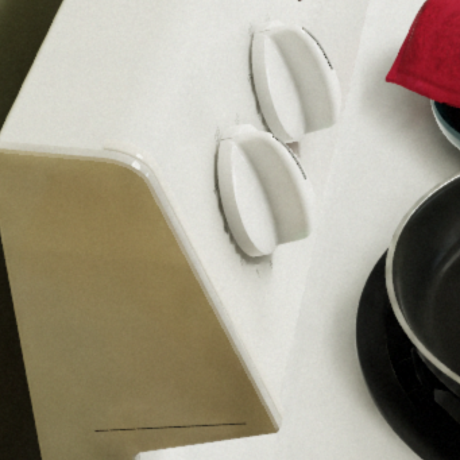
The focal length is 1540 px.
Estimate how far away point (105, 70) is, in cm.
56.2
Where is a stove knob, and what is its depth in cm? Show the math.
Position in the image: (296, 103)
Edge pixels: (274, 20), (312, 132)
Span in the image = √((312 - 274)² + (132 - 20)²) = 118 px
Physical span ≈ 5.0 cm
Depth = focal length · physical span / span in the image = 1540 · 5.0 / 118 = 65.3 cm
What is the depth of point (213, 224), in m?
0.572
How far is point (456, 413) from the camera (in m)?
0.748
